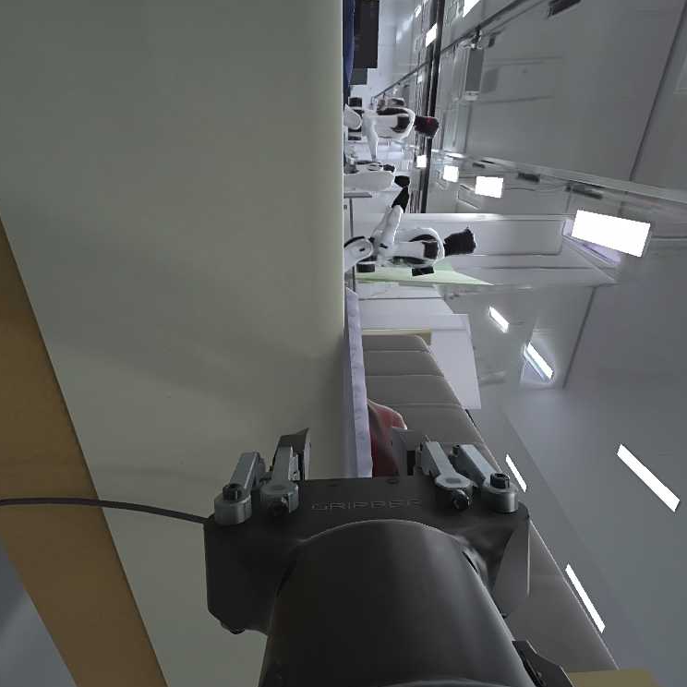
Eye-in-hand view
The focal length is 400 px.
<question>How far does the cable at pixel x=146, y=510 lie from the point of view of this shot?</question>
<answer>23.6 cm</answer>
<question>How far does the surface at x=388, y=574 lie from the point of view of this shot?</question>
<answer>7.0 cm</answer>
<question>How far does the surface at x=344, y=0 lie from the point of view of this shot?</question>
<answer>20.1 cm</answer>
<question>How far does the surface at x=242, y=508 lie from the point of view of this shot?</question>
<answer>11.0 cm</answer>
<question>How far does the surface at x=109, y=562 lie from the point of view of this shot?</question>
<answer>29.8 cm</answer>
